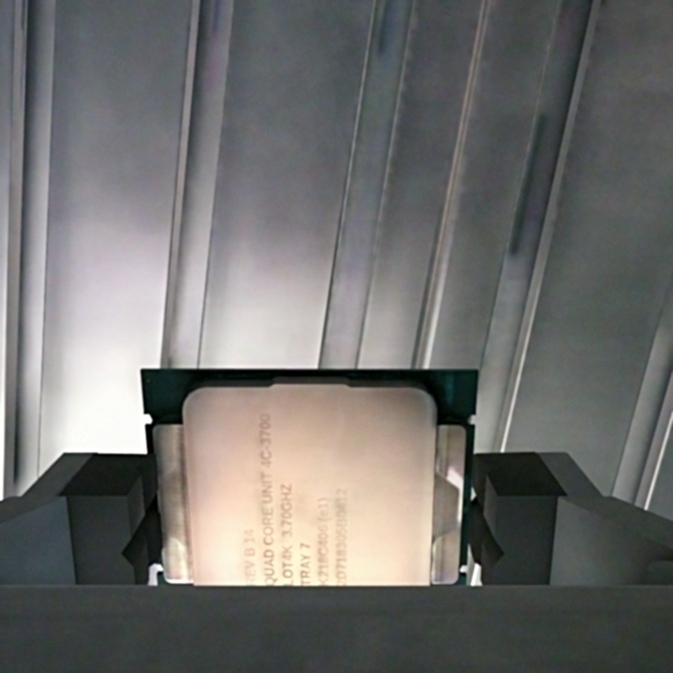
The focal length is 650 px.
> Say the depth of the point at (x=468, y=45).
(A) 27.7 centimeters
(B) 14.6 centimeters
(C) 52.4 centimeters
B
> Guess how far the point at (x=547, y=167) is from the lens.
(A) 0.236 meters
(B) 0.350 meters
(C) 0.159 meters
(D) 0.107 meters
C
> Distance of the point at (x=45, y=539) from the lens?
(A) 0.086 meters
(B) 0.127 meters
A
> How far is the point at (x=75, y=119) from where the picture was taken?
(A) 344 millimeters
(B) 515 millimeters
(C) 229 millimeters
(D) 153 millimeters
D
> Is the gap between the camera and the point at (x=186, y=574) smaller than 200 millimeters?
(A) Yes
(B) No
A
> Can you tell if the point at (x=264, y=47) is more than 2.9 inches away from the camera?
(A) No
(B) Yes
B
